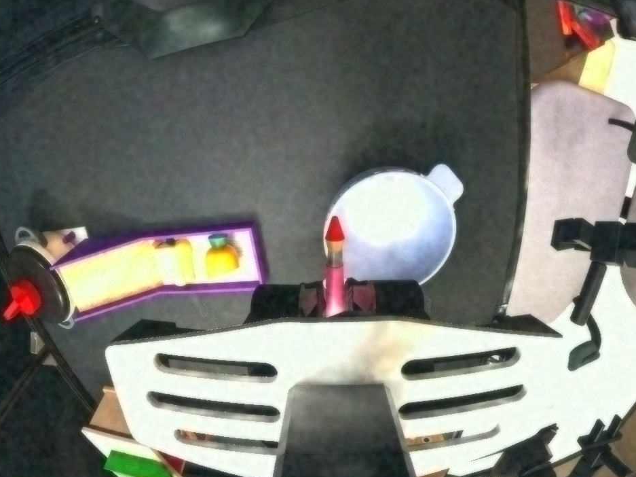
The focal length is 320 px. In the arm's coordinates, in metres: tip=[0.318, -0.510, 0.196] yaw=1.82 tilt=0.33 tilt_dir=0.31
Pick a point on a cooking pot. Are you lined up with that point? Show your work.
Cooking pot: pixel (45, 246)
Spot straight below the gripper: (329, 225)
Error right in the picture ≈ -0.339 m
Error up in the picture ≈ -0.017 m
Picture right, in the arm's axes = (cos(yaw), sin(yaw)) = (cos(1.82), sin(1.82)) = (-0.247, 0.969)
Picture up, in the arm's axes = (-sin(yaw), cos(yaw)) = (-0.969, -0.247)
Move = error right * picture right + error up * picture up = -0.339 * (-0.247, 0.969) + (-0.017) * (-0.969, -0.247) = (0.100, -0.324) m
Target = tip + move = (0.318, -0.510) + (0.100, -0.324) = (0.418, -0.834) m
Distance to move = sqrt(0.100^2 + (-0.324)^2) = 0.339 m
Lined up (within 0.02 m)? 0.339 >= 0.02, so no
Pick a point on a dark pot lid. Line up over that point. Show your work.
Dark pot lid: pixel (28, 270)
Spot straight below the gripper: (329, 225)
Error right in the picture ≈ -0.354 m
Error up in the picture ≈ -0.035 m
Picture right, in the arm's axes = (cos(yaw), sin(yaw)) = (cos(1.82), sin(1.82)) = (-0.247, 0.969)
Picture up, in the arm's axes = (-sin(yaw), cos(yaw)) = (-0.969, -0.247)
Move = error right * picture right + error up * picture up = -0.354 * (-0.247, 0.969) + (-0.035) * (-0.969, -0.247) = (0.121, -0.334) m
Target = tip + move = (0.318, -0.510) + (0.121, -0.334) = (0.439, -0.844) m
Distance to move = sqrt(0.121^2 + (-0.334)^2) = 0.355 m
Already lined up (within 0.02 m)? 0.355 >= 0.02, so no
